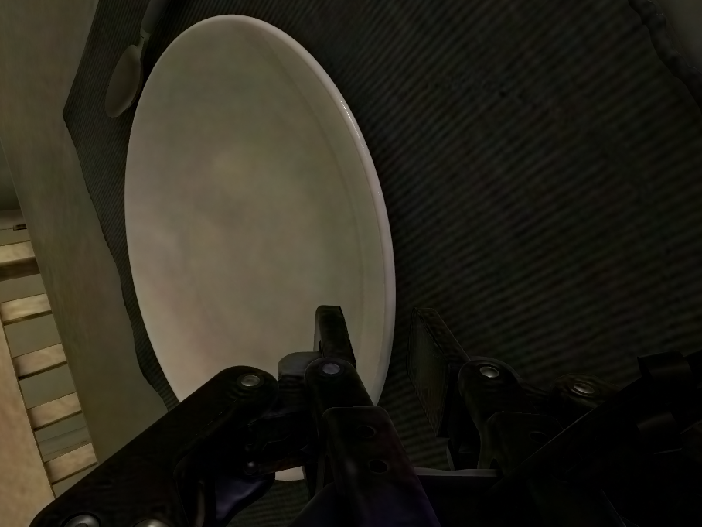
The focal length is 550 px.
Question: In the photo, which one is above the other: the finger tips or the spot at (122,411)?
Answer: The finger tips

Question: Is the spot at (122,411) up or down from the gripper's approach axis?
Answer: Down

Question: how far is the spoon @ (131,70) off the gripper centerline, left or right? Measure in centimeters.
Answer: Left 11.5 cm

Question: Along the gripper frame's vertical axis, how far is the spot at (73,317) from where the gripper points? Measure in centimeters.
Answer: Down 14.1 cm

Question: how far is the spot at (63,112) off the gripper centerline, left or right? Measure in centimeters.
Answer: Left 19.2 cm

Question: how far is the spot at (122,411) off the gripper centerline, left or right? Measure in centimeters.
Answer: Left 15.8 cm

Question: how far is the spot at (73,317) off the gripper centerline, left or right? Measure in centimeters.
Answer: Left 22.3 cm

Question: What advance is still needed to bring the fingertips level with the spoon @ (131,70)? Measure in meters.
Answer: 0.196 m

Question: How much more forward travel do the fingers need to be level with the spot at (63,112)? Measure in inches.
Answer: 11.3 in

